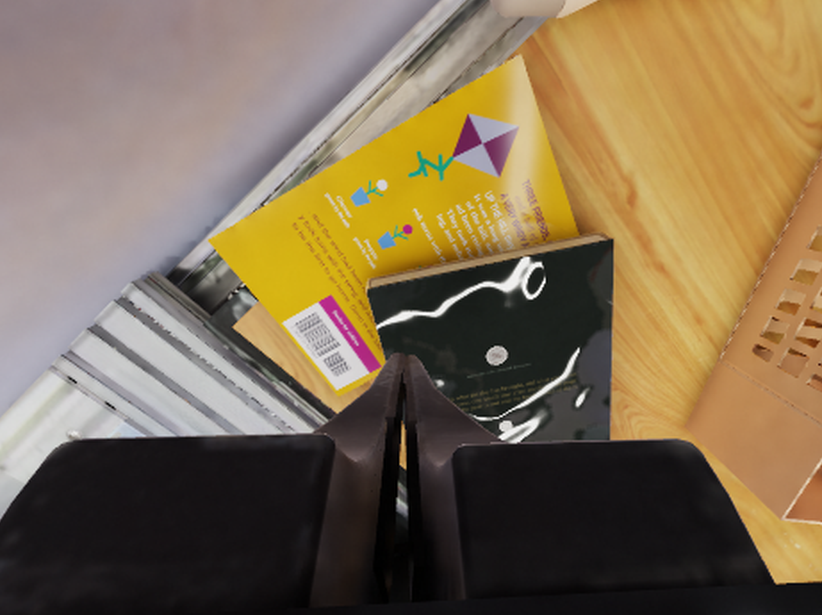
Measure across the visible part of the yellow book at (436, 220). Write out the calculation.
Real size ≈ 19.3 cm
Edge pixels: (274, 318), (552, 152)
Size in the image = sqrt((552 - 274)^2 + (318 - 152)^2) = 324 px
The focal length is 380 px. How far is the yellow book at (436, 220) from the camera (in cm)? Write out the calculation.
Depth = focal length * real size / size in the image = 380 * 19.3 / 324 = 22.6 cm
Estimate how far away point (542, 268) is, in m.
0.227
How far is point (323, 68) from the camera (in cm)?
20.1
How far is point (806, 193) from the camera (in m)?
0.250
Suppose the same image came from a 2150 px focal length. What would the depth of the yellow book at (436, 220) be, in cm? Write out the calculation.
Depth = focal length * real size / size in the image = 2150 * 19.3 / 324 = 128.1 cm
